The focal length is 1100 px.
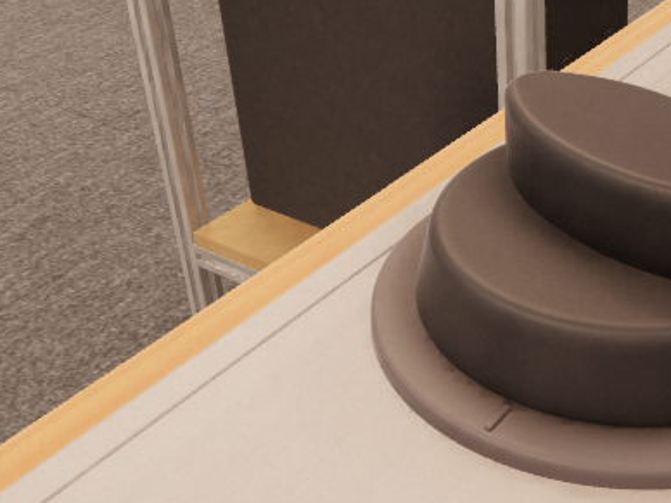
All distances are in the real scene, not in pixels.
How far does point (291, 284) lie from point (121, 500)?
52mm

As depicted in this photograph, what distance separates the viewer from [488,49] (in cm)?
64.2

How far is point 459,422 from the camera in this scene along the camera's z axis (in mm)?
106

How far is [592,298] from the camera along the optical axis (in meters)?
0.10

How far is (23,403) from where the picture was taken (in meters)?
0.99

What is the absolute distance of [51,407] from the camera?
0.98 m

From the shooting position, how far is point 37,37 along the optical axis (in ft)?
5.61

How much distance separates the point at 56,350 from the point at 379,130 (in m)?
0.44

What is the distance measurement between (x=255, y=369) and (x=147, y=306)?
983 mm

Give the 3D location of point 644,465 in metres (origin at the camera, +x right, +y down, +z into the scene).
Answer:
(0.028, 0.019, 0.097)

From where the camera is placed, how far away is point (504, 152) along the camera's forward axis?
0.13 m

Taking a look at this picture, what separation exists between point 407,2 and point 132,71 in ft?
3.15

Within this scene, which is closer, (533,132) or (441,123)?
(533,132)

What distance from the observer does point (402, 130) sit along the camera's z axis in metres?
0.73

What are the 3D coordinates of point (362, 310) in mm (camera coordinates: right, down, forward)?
(3, 7, 126)
